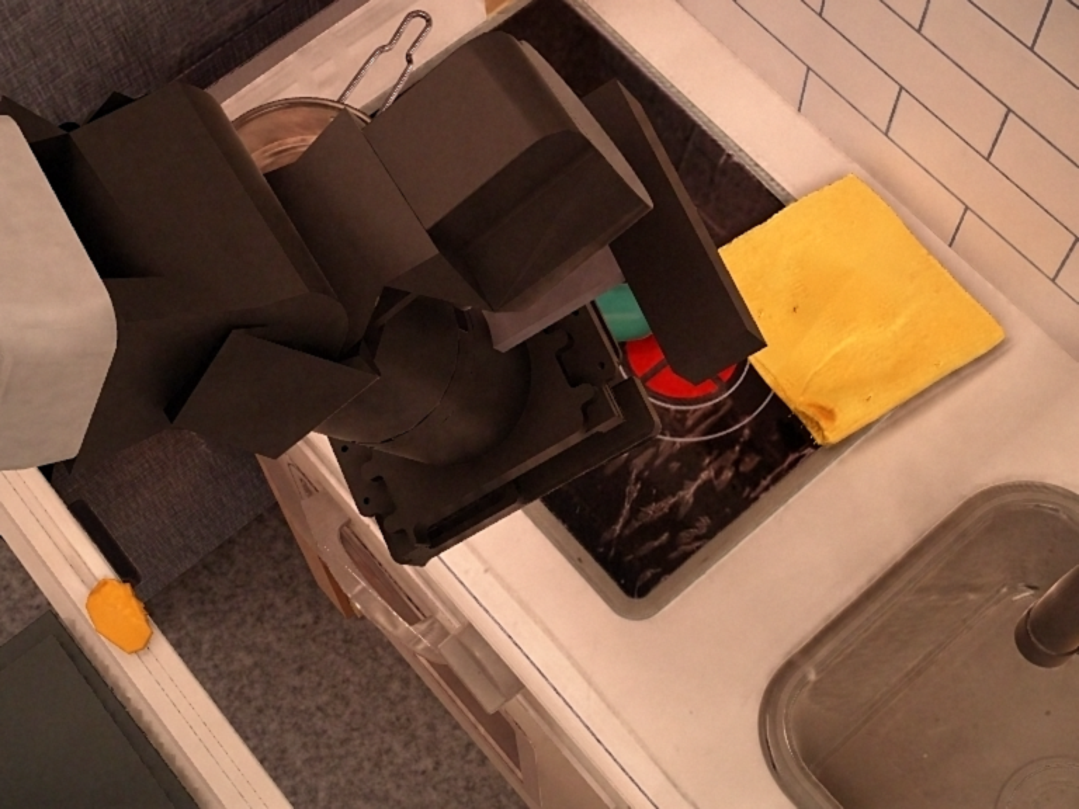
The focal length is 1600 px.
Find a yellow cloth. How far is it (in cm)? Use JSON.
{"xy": [850, 275], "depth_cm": 72.1}
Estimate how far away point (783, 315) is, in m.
0.71
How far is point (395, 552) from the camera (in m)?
0.54
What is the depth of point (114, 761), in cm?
64.2
